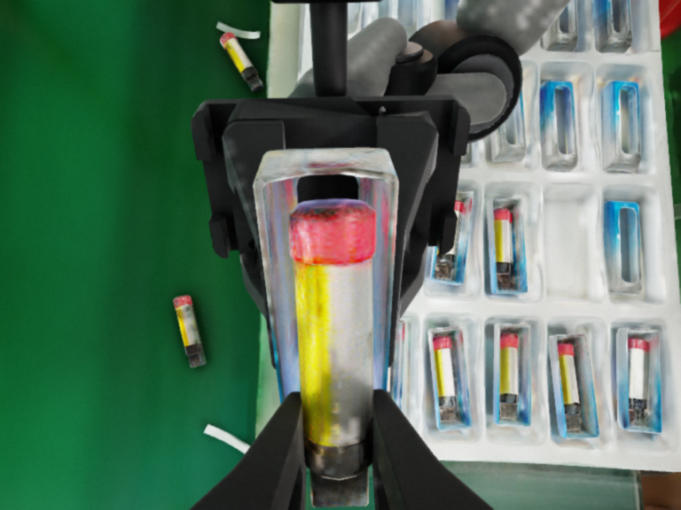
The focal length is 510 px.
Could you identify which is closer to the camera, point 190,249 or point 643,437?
point 643,437

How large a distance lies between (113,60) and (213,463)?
430mm

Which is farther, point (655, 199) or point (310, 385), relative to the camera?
point (655, 199)

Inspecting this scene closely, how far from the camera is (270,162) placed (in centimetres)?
9.5

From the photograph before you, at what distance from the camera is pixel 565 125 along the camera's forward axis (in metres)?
0.460

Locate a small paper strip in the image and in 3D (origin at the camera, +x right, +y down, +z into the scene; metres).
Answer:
(236, 444), at (-0.097, 0.177, 0.472)

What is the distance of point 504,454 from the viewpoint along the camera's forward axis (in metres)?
0.393

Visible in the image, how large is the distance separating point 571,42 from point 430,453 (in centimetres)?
47.6

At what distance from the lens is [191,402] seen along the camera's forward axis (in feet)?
1.579

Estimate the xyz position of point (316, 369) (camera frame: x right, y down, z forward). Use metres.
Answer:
(-0.005, 0.022, 0.098)

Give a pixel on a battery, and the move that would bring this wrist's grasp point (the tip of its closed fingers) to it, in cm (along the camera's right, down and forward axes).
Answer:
[338, 415], offset (0.0, -0.4, -1.4)

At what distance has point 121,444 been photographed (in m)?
0.475

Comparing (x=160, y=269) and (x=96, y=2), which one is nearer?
(x=160, y=269)

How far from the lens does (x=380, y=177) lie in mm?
91

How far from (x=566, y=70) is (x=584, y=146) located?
0.235 feet

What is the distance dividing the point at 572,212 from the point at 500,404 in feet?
0.583

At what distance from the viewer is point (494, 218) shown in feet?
1.426

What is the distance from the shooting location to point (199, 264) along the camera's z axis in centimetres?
50.6

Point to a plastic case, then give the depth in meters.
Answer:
(617, 284), 0.413 meters

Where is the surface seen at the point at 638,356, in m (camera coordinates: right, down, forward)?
(0.240, 0.082, 0.409)
